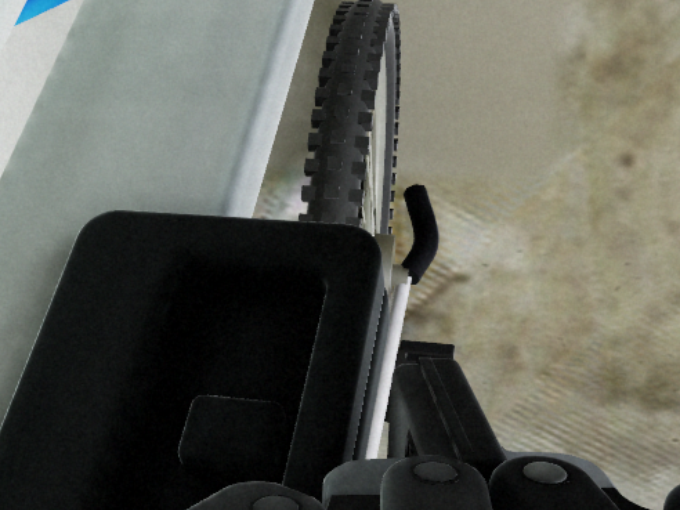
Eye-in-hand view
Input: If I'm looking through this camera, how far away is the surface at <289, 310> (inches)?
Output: 7.3 in.
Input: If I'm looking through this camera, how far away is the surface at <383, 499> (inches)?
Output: 4.7 in.
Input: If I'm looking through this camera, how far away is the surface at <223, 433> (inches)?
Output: 6.5 in.
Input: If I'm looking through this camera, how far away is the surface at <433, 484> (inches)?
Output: 4.8 in.
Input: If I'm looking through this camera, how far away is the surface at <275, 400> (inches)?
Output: 6.9 in.
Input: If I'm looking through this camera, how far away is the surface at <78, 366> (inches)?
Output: 6.8 in.
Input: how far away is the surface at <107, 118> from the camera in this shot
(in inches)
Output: 8.9 in.
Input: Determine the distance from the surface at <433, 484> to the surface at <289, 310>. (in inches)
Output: 2.8 in.
